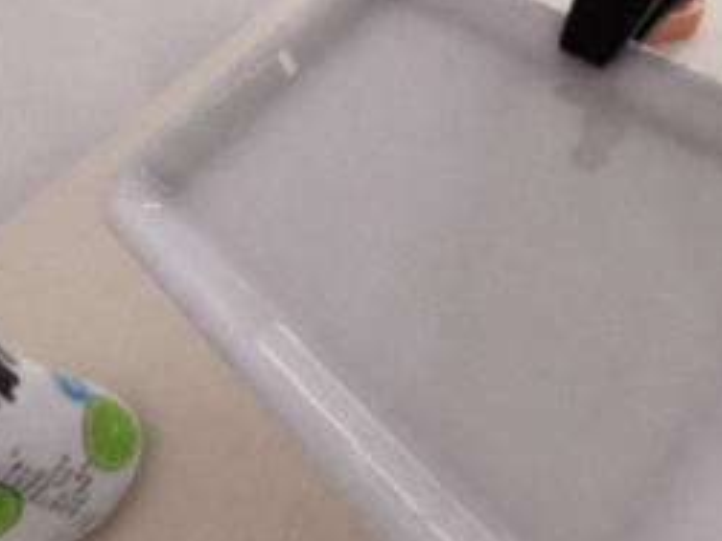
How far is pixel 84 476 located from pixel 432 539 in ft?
0.50

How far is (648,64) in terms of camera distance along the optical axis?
0.15 metres

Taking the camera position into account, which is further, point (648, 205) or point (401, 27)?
point (401, 27)

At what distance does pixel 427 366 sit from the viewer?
0.522 ft

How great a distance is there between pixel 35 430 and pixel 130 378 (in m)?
0.08

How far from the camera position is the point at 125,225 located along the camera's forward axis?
0.657ft

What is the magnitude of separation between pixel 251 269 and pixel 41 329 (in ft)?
0.61

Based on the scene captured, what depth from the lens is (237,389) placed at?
26.1 cm

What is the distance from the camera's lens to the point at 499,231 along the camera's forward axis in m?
0.17

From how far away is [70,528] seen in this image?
8.73 inches

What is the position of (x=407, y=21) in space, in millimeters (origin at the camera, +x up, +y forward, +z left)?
(127, 215, -27)

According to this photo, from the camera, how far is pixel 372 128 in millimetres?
199

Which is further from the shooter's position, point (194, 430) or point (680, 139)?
point (194, 430)

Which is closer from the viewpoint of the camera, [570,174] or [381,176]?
[570,174]

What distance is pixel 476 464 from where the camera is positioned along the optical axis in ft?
0.47

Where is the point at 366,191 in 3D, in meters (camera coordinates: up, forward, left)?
(0.035, 0.189, -0.006)

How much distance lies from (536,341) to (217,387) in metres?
0.18

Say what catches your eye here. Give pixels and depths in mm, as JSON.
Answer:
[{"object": "white tray", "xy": [588, 274], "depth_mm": 150}]
